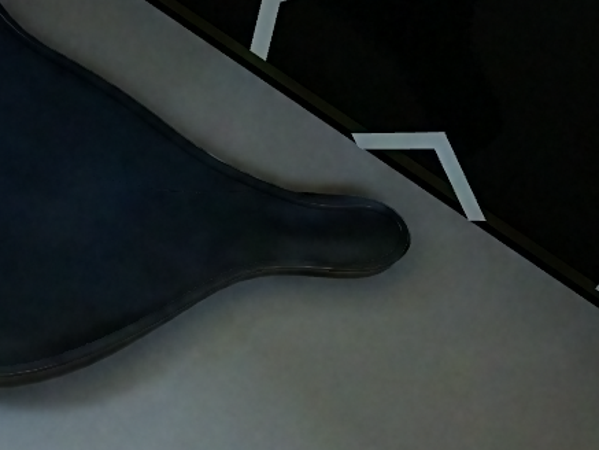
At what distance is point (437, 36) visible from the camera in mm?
221

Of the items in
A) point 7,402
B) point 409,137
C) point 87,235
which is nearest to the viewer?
point 7,402

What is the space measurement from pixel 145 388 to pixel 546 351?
95 millimetres

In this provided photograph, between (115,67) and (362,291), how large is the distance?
8.8 centimetres

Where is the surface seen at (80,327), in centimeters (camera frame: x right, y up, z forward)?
(-4.7, -2.2, 21.0)

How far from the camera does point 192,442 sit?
20.6 centimetres

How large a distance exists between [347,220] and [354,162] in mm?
22

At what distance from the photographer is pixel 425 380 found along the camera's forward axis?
22.5cm

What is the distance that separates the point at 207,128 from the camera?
0.253 meters

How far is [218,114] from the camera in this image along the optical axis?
0.256 m

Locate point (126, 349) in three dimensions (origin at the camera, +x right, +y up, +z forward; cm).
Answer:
(-3.7, -2.7, 21.4)

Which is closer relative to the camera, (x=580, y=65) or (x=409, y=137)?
(x=580, y=65)

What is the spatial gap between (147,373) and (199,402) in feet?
0.042

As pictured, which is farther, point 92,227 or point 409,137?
point 409,137

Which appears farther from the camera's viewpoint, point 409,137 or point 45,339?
point 409,137

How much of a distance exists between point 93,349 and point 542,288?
0.367ft

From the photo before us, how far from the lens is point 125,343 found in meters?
0.213

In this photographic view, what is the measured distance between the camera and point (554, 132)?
219mm

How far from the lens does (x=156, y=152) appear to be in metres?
0.240

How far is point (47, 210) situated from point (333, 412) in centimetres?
7.9

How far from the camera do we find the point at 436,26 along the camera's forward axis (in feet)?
0.719

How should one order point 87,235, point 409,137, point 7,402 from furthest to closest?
point 409,137
point 87,235
point 7,402

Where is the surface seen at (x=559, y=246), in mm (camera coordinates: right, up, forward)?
(63, -5, 240)
